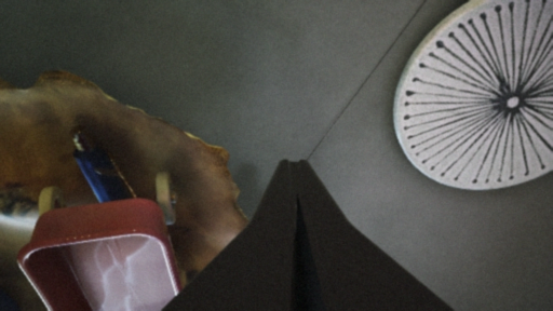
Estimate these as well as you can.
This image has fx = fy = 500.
how far past the spot at (x=287, y=171) is the spot at (x=27, y=218), depth-wise
Answer in centimetres.
=> 11.8cm
closer to camera: the spot at (x=483, y=242) or the spot at (x=90, y=160)?
=> The spot at (x=90, y=160)
Depth reading at the spot at (x=286, y=66), in centimetres?
=> 21.6cm
What's the 3D distance the spot at (x=483, y=242) to the spot at (x=381, y=260), in centimetres?
=> 25.1cm
farther from camera: the spot at (x=273, y=68) or the spot at (x=381, y=260)?
=> The spot at (x=273, y=68)
what is distance between the spot at (x=27, y=218) and the spot at (x=287, y=171)
Answer in centimetres.
=> 16.1cm
